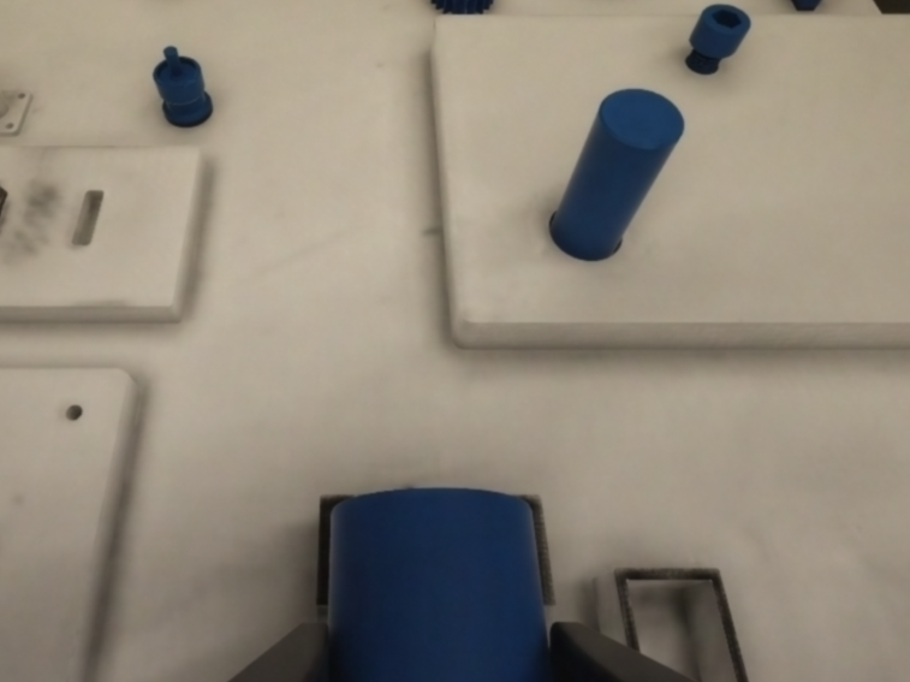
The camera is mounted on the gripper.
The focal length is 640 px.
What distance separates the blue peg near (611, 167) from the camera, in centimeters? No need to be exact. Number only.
12
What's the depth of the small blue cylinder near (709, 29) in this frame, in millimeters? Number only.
168
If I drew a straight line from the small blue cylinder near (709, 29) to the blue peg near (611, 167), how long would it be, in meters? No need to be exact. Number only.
0.08
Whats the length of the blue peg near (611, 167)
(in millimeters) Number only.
39
